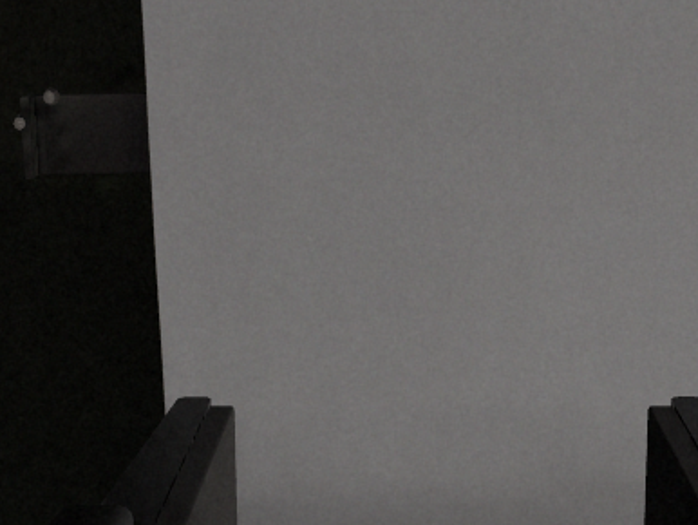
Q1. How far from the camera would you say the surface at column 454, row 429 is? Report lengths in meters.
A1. approximately 0.347 m

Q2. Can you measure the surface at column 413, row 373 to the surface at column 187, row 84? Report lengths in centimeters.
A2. approximately 9.1 cm

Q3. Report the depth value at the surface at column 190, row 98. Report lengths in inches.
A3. approximately 13.0 in

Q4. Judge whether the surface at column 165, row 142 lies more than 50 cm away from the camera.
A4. no

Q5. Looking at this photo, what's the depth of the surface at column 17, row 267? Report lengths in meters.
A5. approximately 1.027 m

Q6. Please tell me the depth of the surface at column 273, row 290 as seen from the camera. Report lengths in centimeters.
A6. approximately 33.9 cm

